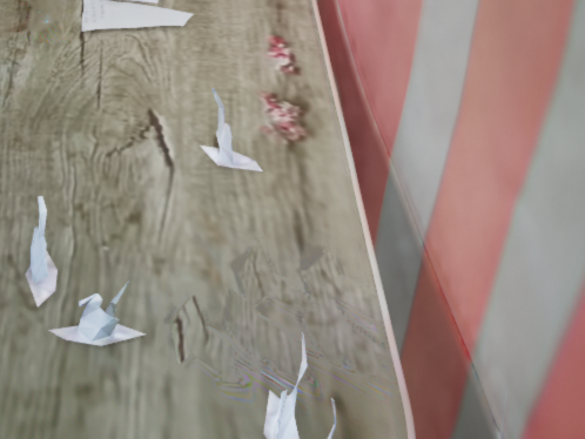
The depth of the white paper sheet at pixel (94, 15) is 36.9 in.
The spot at (257, 191) and the spot at (298, 18) differ in depth, and the closer of them is the spot at (257, 191).
The depth of the spot at (112, 85) is 33.7 in.
The spot at (196, 135) sits 31.8 in from the camera.
From where the picture was taken, the spot at (143, 106) is about 32.8 in away.
The distance from the camera to the spot at (174, 174) is 30.2 in.
The spot at (27, 189) sits 29.2 in from the camera.
